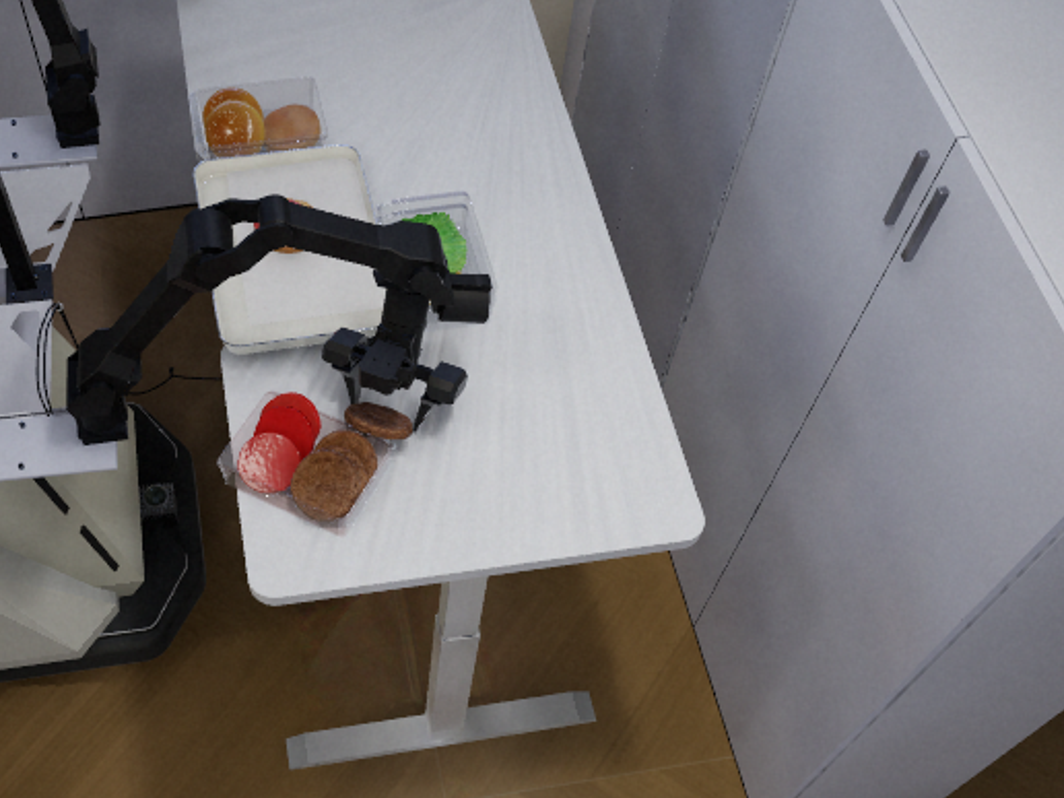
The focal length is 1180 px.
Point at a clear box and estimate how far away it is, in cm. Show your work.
Pixel: (262, 91)
Edge pixels: (194, 125), (323, 110)
Apparent span = sqrt((323 - 194)^2 + (125 - 110)^2) = 130 px
Real span: about 20.3 cm
Distance = focal length * real span / apparent span = 1180 * 20.3 / 130 = 184.3 cm
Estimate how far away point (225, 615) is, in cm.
238.4
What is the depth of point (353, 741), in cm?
223.7
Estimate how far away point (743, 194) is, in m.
1.884
